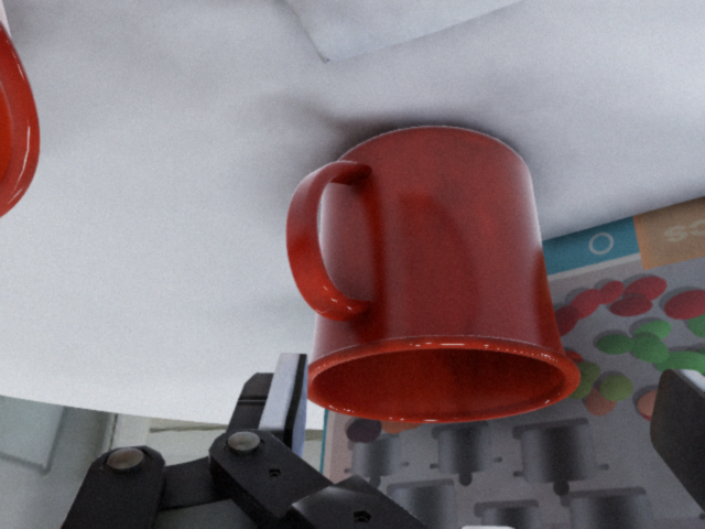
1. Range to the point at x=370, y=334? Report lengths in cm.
17.9
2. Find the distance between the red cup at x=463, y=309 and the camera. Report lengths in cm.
17.7
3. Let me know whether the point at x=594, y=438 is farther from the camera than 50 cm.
No
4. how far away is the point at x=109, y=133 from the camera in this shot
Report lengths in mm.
219
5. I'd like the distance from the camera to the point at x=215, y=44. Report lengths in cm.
18.3
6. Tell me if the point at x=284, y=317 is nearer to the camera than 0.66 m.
Yes
